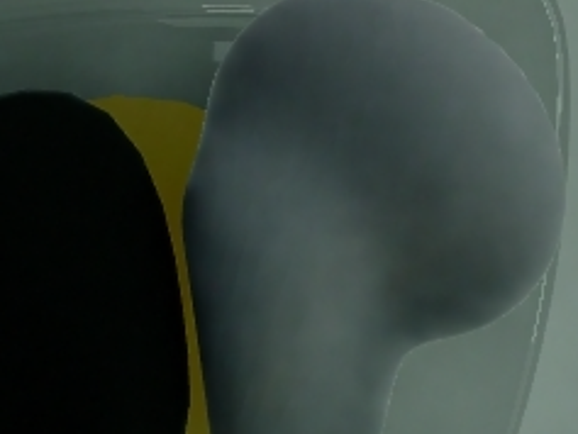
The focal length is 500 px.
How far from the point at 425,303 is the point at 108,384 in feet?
0.19

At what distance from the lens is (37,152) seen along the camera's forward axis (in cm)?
7.6

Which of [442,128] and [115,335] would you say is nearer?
[442,128]

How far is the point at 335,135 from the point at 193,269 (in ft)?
0.11

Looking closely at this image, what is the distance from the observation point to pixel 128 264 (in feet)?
0.27

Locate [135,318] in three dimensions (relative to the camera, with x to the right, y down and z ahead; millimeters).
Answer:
(-27, 18, 84)

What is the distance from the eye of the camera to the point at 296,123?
2.72 inches

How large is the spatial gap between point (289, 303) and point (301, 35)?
0.04 meters

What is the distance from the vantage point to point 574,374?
0.491 ft

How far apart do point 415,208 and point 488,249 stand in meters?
0.01

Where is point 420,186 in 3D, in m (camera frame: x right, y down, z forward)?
(0.017, -0.004, 0.064)

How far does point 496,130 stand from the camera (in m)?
0.06

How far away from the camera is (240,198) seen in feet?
0.24

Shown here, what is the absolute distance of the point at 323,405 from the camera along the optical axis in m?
0.08

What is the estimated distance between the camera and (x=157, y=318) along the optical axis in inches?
3.38

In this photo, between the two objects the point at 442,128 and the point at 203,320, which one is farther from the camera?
the point at 203,320

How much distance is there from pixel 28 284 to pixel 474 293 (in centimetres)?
7.3

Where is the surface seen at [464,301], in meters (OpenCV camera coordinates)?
(0.027, 0.012, 0.073)

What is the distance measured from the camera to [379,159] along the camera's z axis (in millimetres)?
65
